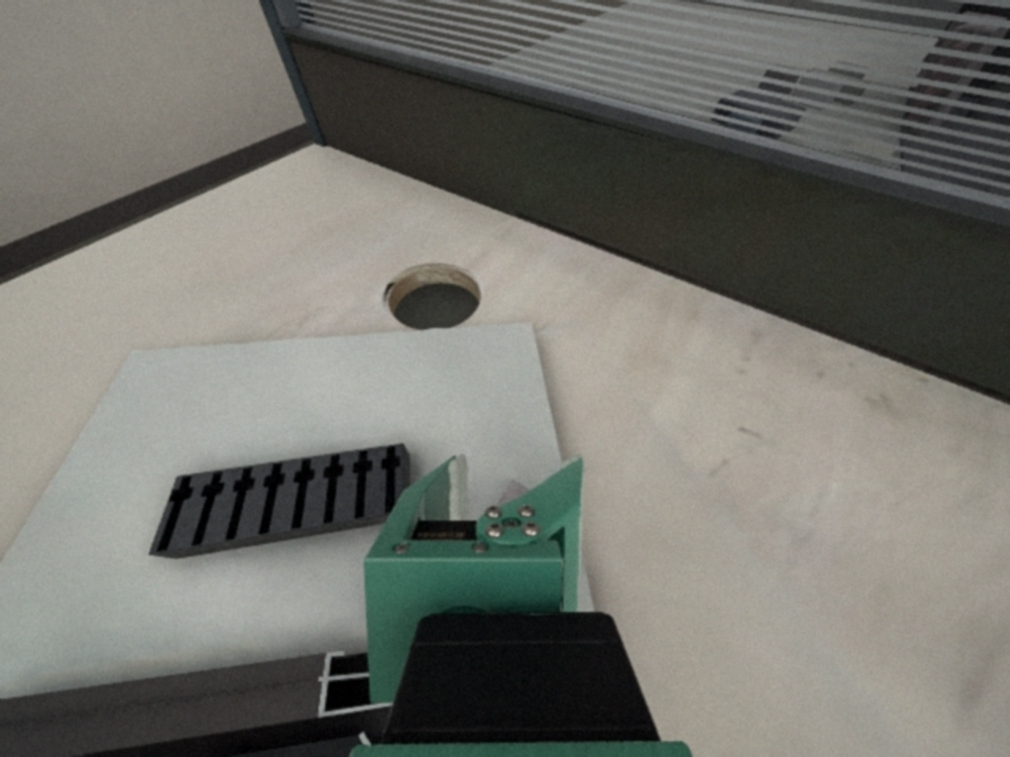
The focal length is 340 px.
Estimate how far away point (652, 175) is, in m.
0.275
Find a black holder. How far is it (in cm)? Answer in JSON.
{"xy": [329, 492], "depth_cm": 17.8}
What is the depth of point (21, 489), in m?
0.204
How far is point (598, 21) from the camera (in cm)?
24.0
